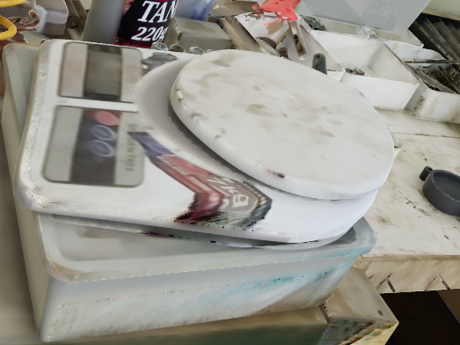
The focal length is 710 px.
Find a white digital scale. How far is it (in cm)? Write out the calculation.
Location: (229, 125)
Edges: (26, 116), (392, 162)
Apparent size = sqrt((392 - 26)^2 + (162 - 116)^2) = 369 px
True size: about 23.3 cm
Distance = focal length * true size / apparent size = 710 * 23.3 / 369 = 44.8 cm
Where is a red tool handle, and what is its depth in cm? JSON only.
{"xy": [286, 3], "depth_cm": 79.7}
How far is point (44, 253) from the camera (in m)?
0.361
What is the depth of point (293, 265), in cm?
44.6
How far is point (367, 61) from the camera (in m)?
0.869
